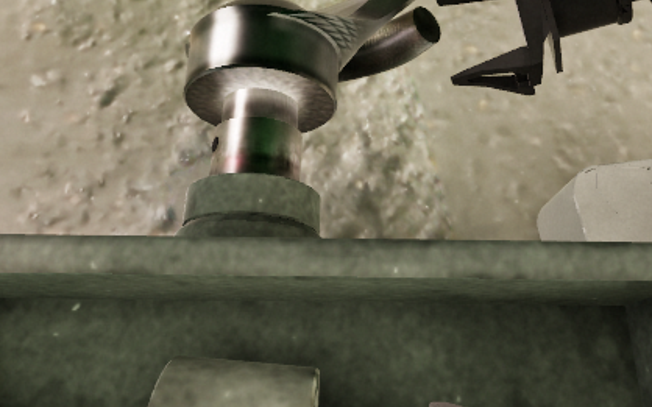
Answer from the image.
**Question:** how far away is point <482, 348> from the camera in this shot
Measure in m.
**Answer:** about 0.15 m

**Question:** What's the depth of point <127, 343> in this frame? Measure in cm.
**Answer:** about 16 cm

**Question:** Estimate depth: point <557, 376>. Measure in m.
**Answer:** about 0.15 m

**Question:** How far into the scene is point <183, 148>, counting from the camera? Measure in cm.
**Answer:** about 123 cm

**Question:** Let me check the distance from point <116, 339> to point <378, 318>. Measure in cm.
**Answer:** about 7 cm

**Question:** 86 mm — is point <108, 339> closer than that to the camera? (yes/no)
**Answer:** no

